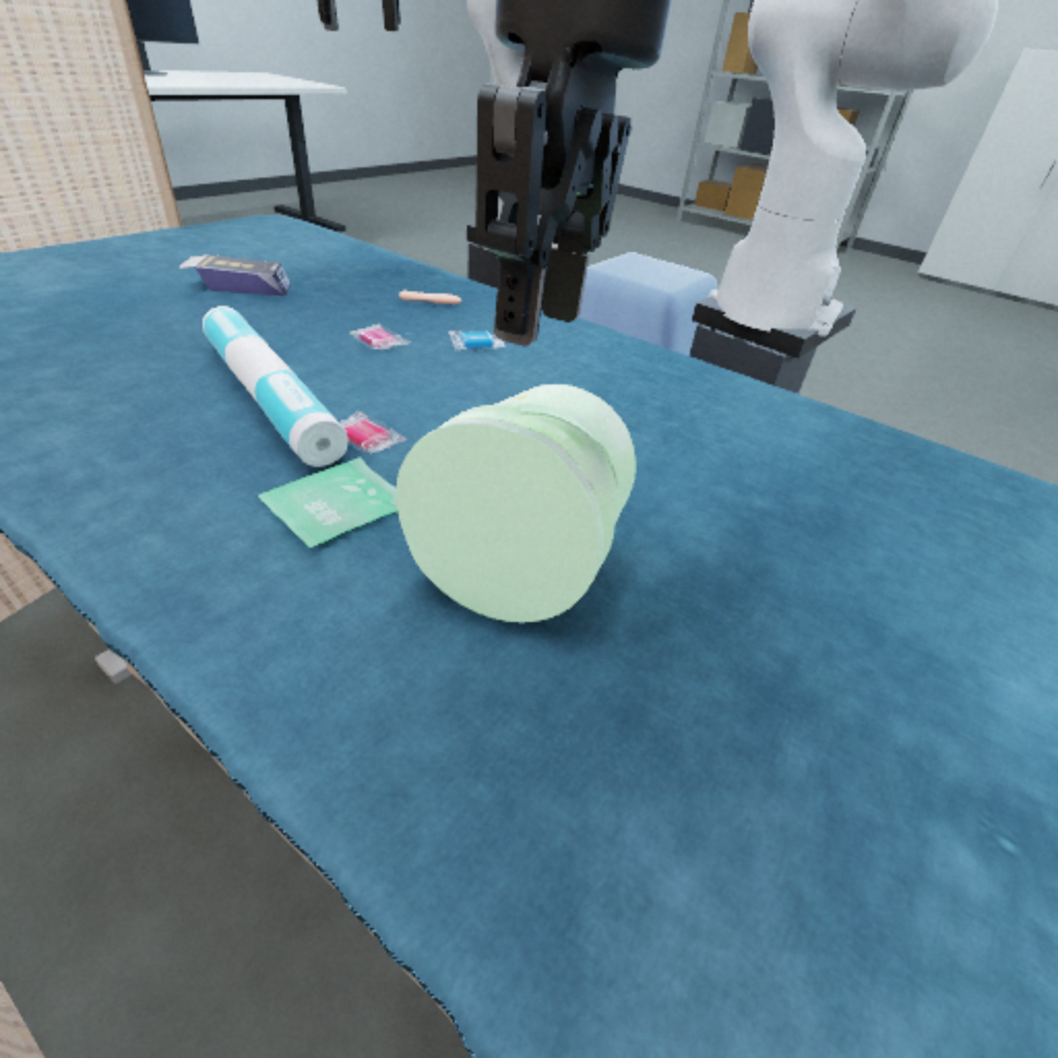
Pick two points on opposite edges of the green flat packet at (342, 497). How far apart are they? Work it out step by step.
Actual span ≈ 9.0 cm
Endpoints: (285, 520), (383, 481)
Apparent span = √((383 - 285)² + (520 - 481)²) = 105 px
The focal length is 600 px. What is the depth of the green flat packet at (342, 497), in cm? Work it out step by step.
Depth = focal length · actual span / apparent span = 600 · 9.0 / 105 = 51.4 cm
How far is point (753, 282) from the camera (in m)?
0.830
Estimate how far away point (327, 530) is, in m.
0.470
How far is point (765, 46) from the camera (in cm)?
71.0
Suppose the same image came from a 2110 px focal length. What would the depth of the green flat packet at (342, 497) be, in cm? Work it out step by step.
Depth = focal length · actual span / apparent span = 2110 · 9.0 / 105 = 180.9 cm
